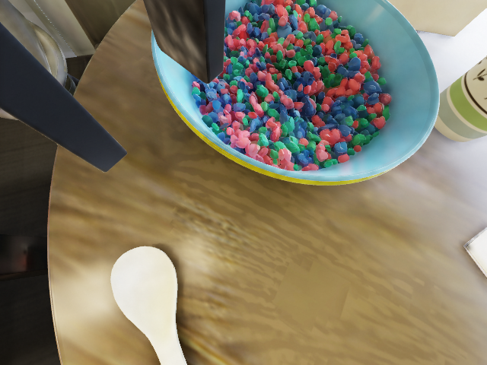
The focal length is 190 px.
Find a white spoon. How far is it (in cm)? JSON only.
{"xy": [143, 291], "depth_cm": 12.2}
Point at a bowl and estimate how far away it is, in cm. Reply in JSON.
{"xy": [383, 24], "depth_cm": 14.2}
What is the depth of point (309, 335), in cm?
12.8
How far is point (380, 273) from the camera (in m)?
0.15
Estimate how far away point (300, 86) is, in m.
0.13
